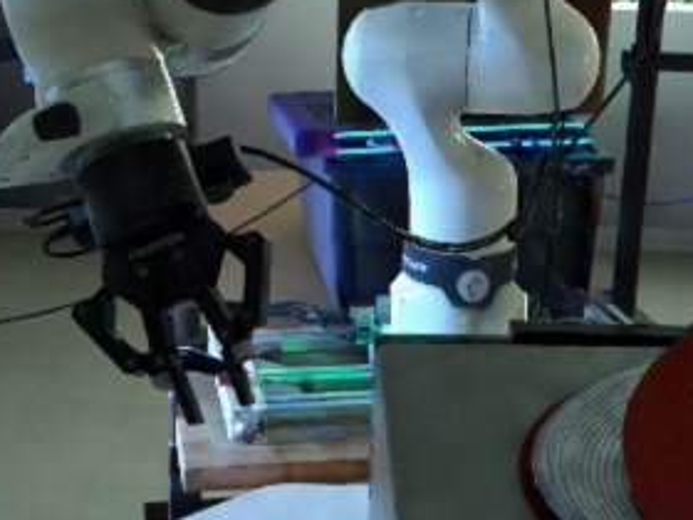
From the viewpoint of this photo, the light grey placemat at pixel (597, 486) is 26.3 in away.
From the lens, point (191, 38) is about 37.1 in away.
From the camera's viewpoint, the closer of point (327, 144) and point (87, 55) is point (87, 55).
